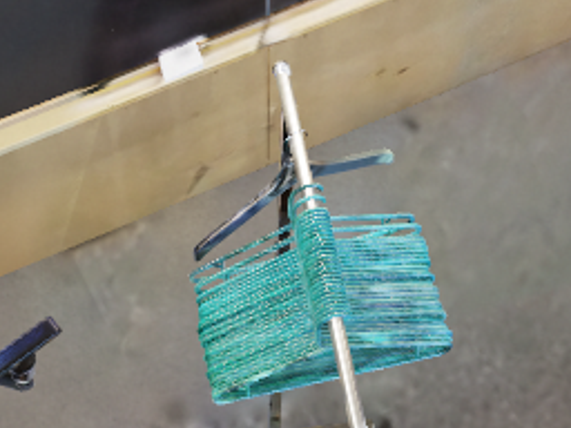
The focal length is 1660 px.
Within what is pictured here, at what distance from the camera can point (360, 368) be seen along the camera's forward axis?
285.9cm

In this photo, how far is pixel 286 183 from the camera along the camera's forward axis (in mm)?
2953

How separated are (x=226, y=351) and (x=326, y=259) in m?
0.258

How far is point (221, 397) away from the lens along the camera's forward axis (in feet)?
9.302

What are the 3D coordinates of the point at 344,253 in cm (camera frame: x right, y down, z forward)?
(10.1, 6.7, 286.9)

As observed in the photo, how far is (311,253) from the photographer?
272.9 centimetres

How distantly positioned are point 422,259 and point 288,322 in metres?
0.282

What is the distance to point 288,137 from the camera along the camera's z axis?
2.847 m

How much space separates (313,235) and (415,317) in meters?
0.262

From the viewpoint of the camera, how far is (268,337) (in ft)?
9.211

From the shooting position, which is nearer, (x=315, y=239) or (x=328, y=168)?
(x=315, y=239)

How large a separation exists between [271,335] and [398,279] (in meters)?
0.263

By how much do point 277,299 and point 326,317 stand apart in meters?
0.184

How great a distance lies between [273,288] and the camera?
2.841m

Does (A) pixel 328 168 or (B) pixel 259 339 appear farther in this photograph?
(A) pixel 328 168

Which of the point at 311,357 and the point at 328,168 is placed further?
the point at 328,168

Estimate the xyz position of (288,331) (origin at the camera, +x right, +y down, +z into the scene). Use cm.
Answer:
(0.5, 19.7, 280.1)

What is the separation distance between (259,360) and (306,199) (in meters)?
0.281

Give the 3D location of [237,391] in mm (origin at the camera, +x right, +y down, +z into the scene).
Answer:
(-82, 303, 2842)

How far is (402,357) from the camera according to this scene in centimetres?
287.1

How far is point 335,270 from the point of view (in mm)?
2709
